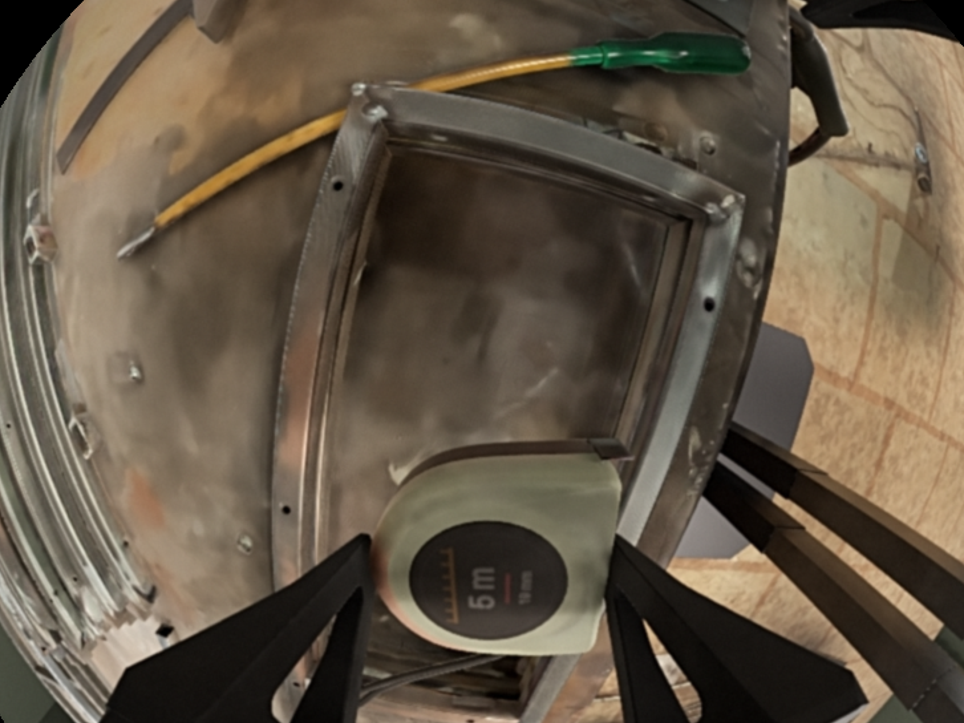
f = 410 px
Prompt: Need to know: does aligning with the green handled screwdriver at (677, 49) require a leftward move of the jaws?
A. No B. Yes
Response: A

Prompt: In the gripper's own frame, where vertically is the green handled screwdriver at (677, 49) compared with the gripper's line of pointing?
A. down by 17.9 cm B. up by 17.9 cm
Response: B

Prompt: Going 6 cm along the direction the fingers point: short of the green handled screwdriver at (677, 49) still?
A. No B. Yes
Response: B

